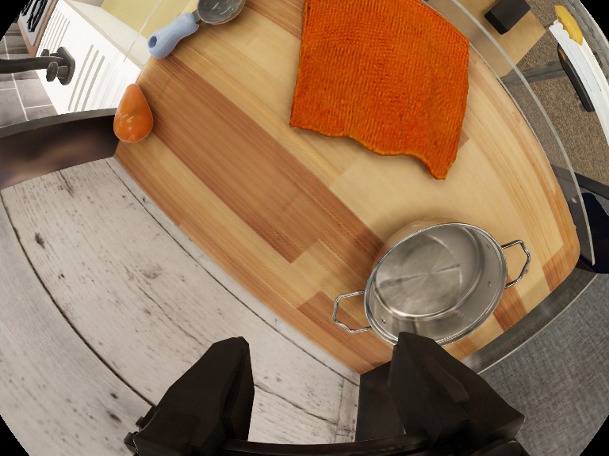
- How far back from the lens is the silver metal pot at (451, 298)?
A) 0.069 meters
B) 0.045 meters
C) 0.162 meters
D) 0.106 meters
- C
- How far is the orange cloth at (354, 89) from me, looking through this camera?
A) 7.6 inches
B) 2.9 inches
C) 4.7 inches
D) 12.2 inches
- C
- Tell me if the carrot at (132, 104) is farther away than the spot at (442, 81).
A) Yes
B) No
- A
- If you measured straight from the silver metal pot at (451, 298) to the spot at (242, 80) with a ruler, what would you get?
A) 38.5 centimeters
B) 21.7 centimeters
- B
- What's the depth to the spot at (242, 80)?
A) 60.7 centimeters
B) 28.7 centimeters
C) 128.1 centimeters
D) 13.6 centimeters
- D
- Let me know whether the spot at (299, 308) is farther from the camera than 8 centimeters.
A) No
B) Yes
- B
